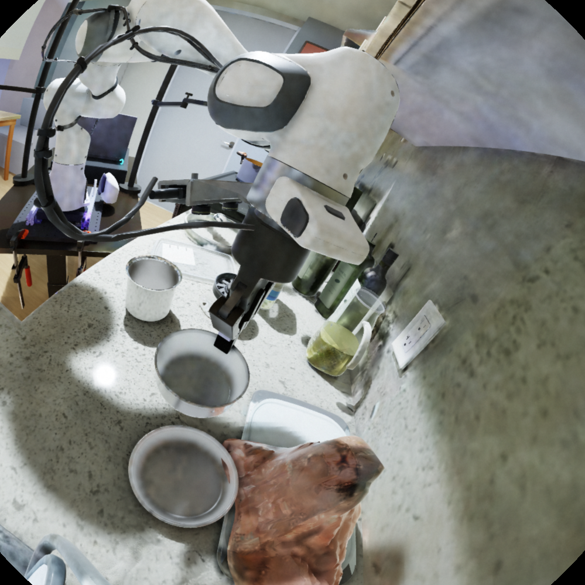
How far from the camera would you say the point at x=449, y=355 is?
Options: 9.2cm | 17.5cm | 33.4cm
33.4cm

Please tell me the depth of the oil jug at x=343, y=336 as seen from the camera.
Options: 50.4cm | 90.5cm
50.4cm

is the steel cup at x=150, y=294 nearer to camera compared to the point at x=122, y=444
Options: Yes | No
No

